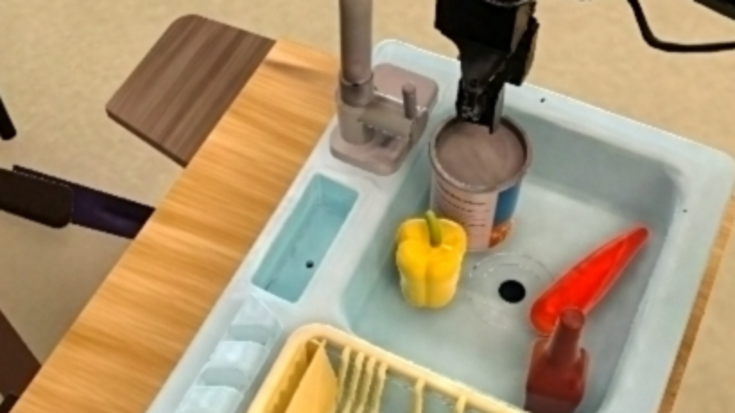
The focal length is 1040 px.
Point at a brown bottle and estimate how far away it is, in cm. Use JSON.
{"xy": [553, 388], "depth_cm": 61.4}
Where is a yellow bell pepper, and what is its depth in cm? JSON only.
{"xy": [438, 245], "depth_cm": 66.4}
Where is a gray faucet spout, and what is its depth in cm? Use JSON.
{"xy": [354, 17], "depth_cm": 61.3}
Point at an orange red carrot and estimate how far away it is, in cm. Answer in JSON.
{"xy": [601, 272], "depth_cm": 68.4}
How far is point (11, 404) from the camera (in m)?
0.73
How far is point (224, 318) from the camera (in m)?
0.64
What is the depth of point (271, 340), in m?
0.62
